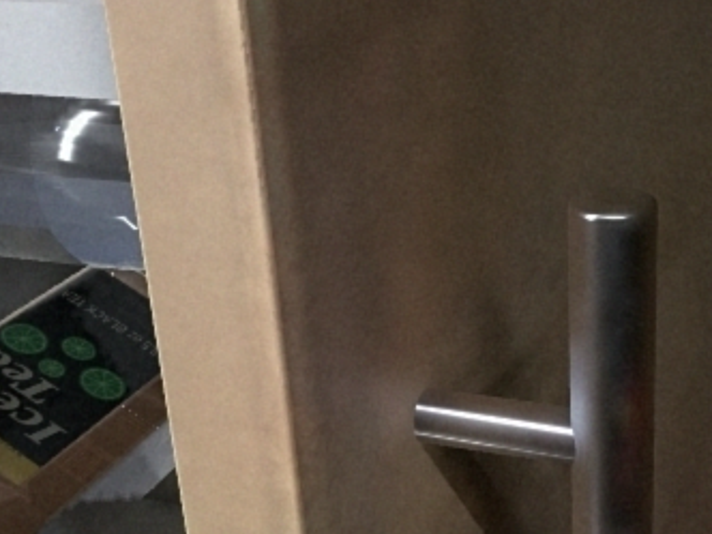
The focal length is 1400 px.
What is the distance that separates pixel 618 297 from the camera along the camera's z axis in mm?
184

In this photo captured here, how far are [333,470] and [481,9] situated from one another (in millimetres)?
77

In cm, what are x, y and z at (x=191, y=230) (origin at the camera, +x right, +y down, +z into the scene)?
(-1.9, -0.4, 16.6)

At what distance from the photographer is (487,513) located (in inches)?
9.58

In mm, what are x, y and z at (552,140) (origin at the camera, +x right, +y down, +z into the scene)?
(36, -23, 256)

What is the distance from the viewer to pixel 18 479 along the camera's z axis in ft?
1.324

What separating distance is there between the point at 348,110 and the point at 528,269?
0.083 metres

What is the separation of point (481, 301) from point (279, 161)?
0.075m

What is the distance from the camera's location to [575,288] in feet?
0.614

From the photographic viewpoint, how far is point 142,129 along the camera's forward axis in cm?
16.3

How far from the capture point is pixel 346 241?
0.591 feet

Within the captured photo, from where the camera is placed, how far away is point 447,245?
8.38 inches

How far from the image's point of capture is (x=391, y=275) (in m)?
0.194

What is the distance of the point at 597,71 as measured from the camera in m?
0.279

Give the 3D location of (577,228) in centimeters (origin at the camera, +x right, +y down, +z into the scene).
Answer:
(2.9, -0.5, 18.3)
